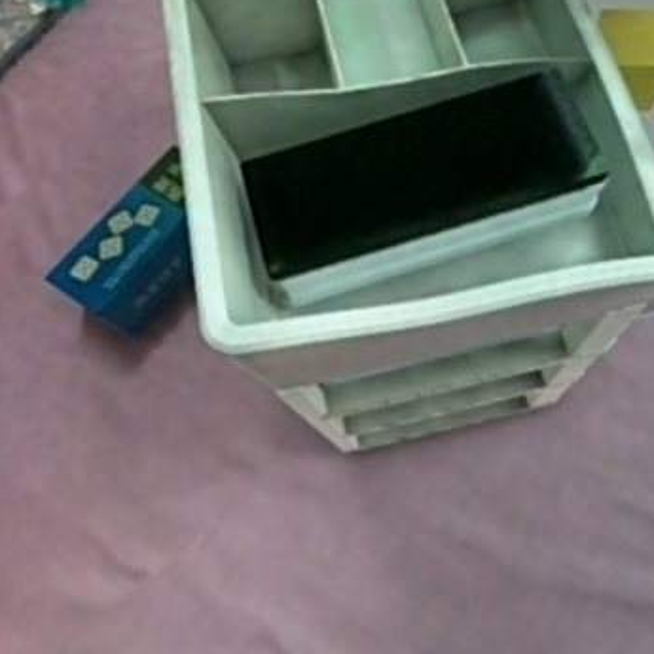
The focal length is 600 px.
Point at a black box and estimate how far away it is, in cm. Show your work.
Pixel: (353, 184)
Edge pixels: (258, 237), (593, 136)
Size in the image = sqrt((593 - 258)^2 + (237 - 136)^2) = 350 px
True size: about 11.9 cm
Depth = focal length * true size / size in the image = 600 * 11.9 / 350 = 20.4 cm
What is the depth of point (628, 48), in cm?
28.7
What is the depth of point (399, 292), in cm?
22.5
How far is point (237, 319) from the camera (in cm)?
18.2
